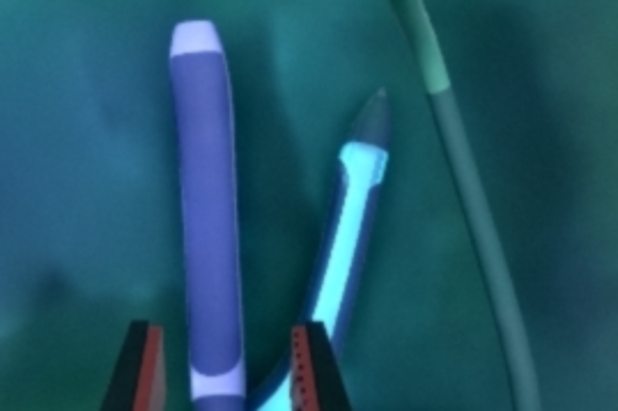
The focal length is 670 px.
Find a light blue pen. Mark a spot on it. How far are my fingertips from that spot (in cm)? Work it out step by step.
Where the fingertips would meet: at (227, 364), depth ≈ 16.8 cm
Light blue pen: at (361, 141), depth ≈ 27.3 cm
Ahead = object depth − fingertip depth = 27.3 − 16.8 = 10.5 cm
Right of the fingertips ≈ 5.3 cm
Down from the fingertips ≈ -7.5 cm
Total distance = √(ahead² + right² + down²) = √(10.5² + 5.3² + (-7.5)²) = 13.9 cm
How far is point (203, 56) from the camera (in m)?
0.26
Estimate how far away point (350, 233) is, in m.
0.26
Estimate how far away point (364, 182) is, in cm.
26.7
